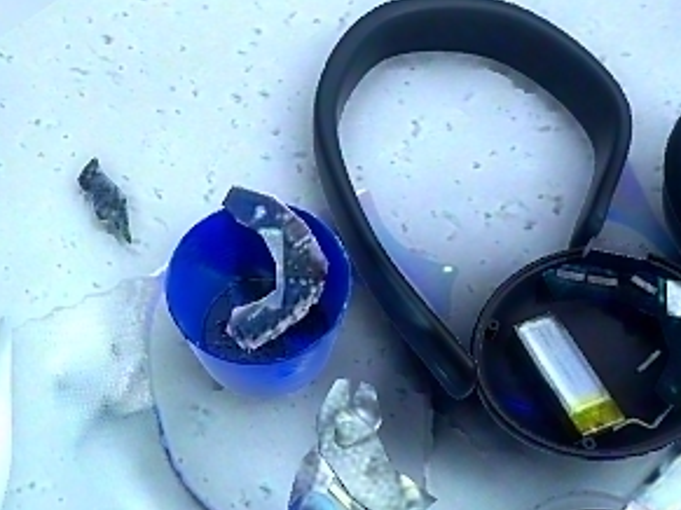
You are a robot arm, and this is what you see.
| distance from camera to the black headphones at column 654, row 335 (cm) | 30 |
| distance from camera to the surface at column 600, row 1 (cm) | 39 |
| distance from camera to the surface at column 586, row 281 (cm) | 29 |
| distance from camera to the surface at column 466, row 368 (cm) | 26 |
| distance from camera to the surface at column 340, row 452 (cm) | 17 |
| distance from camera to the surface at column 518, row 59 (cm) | 36 |
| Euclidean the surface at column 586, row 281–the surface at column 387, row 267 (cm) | 7 |
